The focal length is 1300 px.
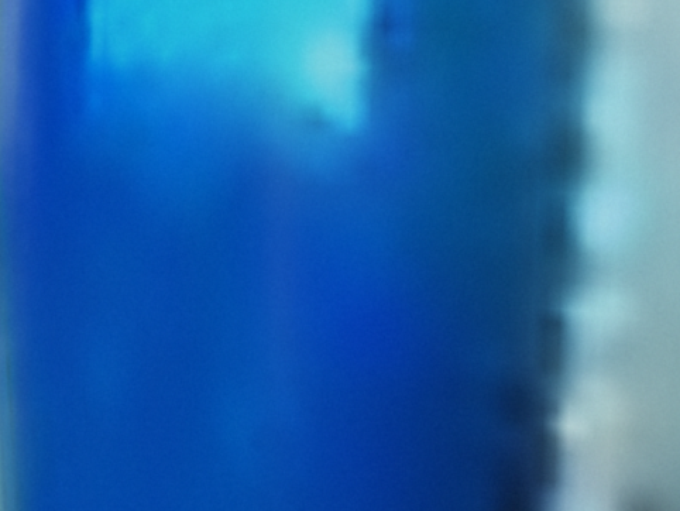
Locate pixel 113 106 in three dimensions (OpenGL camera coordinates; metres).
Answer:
(-0.017, 0.011, -0.099)

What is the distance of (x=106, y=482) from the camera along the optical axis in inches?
3.94

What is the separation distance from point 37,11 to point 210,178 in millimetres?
26

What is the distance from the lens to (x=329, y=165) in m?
0.088

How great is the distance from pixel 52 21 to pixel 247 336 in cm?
3.3

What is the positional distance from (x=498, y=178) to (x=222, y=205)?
0.064 feet

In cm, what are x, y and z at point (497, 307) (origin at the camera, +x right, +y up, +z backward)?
(1.0, -0.3, -8.5)

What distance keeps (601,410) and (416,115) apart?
2.2cm

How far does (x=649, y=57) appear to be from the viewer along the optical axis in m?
0.084

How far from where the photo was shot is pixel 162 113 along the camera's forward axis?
0.095 m

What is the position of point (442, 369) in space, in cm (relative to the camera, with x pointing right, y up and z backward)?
(0.7, -0.7, -8.6)

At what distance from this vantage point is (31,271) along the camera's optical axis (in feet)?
0.353

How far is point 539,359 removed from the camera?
8.5 cm

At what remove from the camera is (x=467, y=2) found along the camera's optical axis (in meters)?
0.085

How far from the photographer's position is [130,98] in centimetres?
9.8

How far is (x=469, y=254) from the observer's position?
85mm
